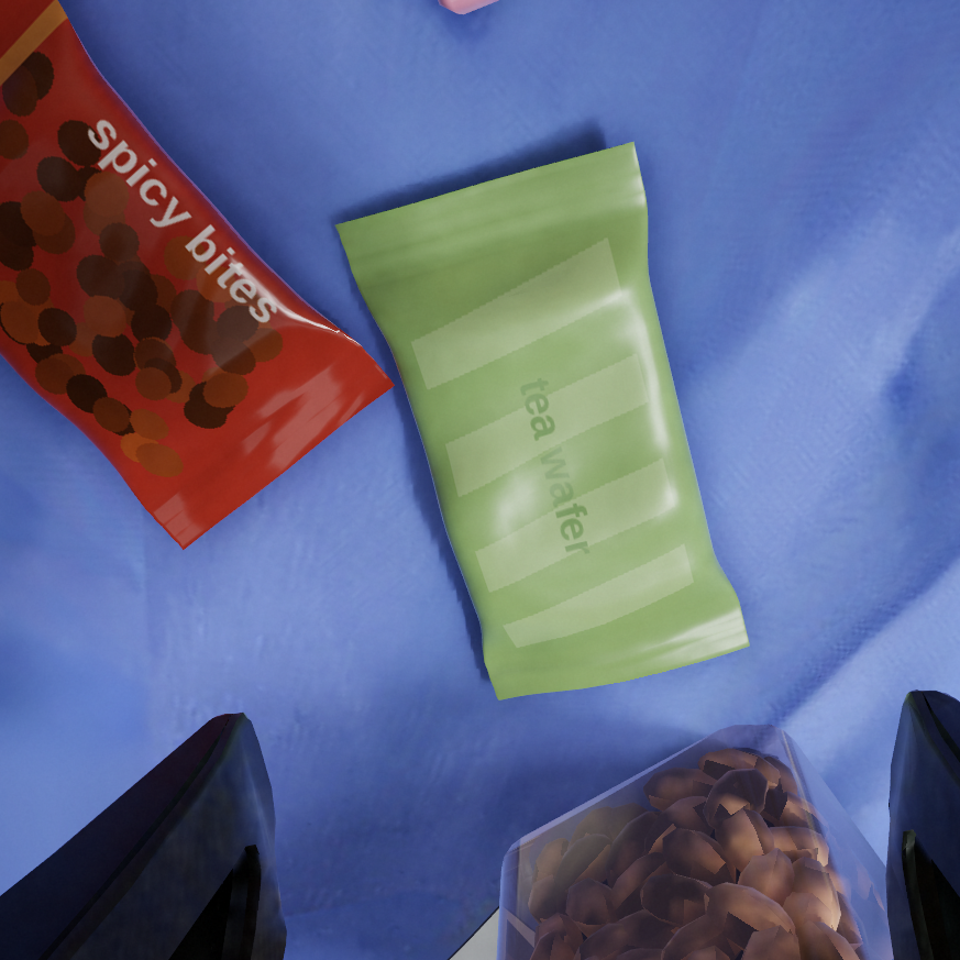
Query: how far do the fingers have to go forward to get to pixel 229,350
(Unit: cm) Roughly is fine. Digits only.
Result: 10
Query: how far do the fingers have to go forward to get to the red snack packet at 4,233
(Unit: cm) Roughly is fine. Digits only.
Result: 11
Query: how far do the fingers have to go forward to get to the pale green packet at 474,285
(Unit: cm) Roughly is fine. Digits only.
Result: 11
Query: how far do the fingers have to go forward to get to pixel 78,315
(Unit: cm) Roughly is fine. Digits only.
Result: 11
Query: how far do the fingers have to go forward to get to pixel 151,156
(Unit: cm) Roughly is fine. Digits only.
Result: 11
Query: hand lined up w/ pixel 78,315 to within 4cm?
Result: no
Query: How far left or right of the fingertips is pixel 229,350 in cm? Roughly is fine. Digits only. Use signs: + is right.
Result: -6
